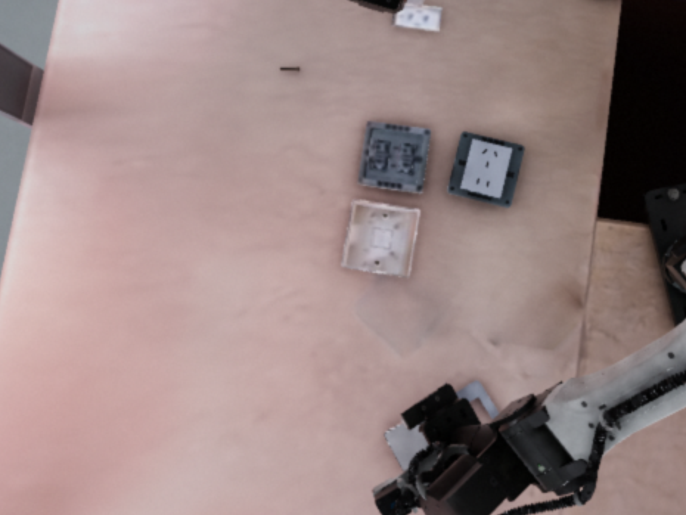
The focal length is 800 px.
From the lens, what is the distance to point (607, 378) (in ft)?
2.132

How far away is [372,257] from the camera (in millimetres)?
1012

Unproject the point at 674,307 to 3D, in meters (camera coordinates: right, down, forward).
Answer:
(0.404, 0.061, 0.962)

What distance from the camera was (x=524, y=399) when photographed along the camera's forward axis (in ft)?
2.424

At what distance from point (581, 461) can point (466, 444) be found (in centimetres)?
16.1

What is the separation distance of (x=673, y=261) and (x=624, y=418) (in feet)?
0.931

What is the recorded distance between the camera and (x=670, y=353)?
1.949 feet

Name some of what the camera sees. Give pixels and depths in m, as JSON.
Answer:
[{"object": "socket module", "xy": [474, 173], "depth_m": 0.981}, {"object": "grey switch module", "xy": [404, 168], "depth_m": 1.000}, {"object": "empty white back box", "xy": [390, 250], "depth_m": 1.011}]

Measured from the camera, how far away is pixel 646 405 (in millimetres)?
620

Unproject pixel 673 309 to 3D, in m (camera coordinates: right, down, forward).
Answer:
(0.402, 0.063, 0.962)

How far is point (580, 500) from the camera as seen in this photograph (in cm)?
71.5

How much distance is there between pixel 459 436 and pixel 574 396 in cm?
20.1

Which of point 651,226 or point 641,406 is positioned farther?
point 651,226

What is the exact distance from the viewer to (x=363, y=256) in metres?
1.013

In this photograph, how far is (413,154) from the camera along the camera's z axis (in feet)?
3.281

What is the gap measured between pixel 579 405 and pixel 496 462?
4.60 inches

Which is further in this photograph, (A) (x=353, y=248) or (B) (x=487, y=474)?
(A) (x=353, y=248)

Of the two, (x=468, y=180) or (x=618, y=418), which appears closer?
(x=618, y=418)
